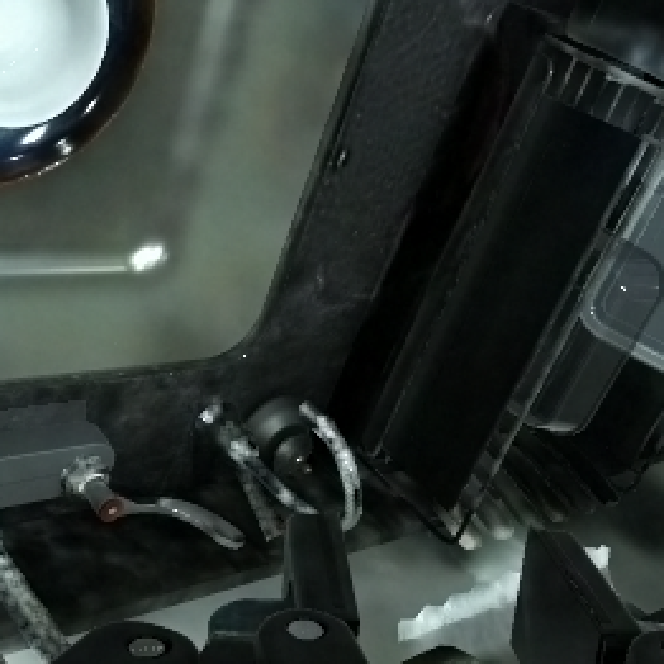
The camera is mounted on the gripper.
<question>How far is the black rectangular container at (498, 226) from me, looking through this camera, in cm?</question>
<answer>It's roughly 77.3 centimeters from the lens.</answer>
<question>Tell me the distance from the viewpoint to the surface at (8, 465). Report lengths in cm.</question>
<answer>Approximately 65.1 centimeters.</answer>
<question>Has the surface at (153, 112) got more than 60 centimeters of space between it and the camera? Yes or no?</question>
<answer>yes</answer>
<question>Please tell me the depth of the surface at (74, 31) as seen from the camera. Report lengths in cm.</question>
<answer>Maybe 68.1 centimeters.</answer>
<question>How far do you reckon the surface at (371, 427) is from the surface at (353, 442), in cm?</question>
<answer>8.1 centimeters or so.</answer>
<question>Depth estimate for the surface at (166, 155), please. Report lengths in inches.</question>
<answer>Close to 32.4 inches.</answer>
